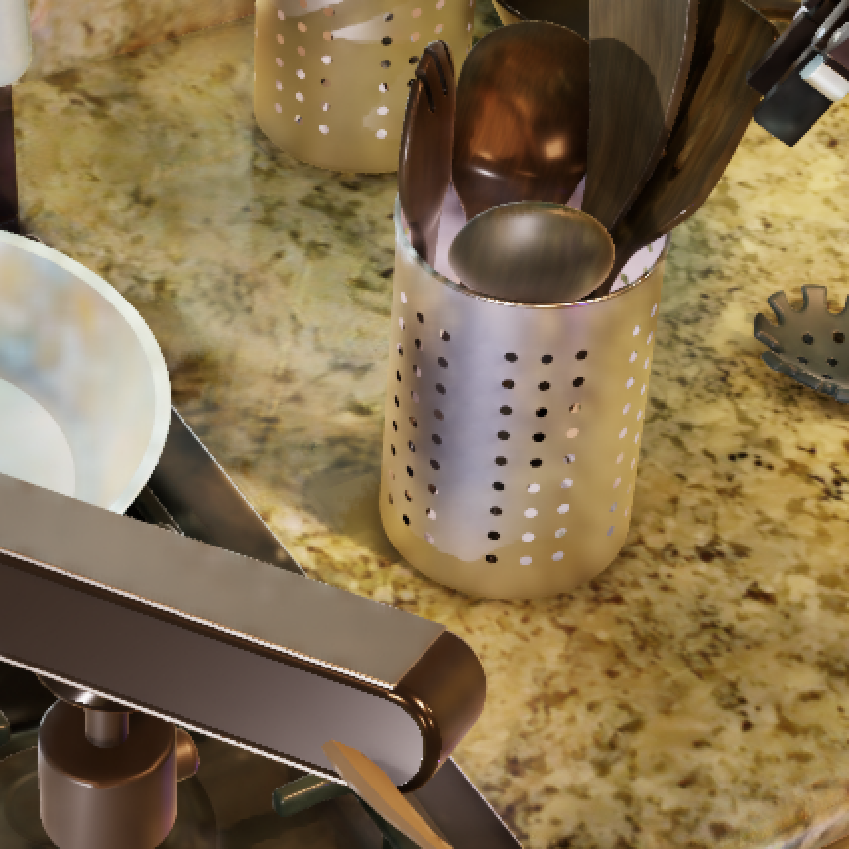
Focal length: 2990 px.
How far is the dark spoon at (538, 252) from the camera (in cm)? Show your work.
Real span: about 6.9 cm
Opposite edges: (448, 252), (614, 252)
Span in the image = 614 - 448 = 166 px
Distance from the camera = focal length * real span / span in the image = 2990 * 6.9 / 166 = 124.3 cm
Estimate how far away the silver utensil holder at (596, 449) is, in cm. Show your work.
Real span: about 11.6 cm
Opposite edges: (386, 377), (644, 416)
Span in the image = sqrt((644 - 386)^2 + (416 - 377)^2) = 261 px
Distance from the camera = focal length * real span / span in the image = 2990 * 11.6 / 261 = 132.9 cm
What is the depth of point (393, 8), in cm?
153.7
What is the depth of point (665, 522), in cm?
140.9
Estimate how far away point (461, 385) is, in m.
1.289
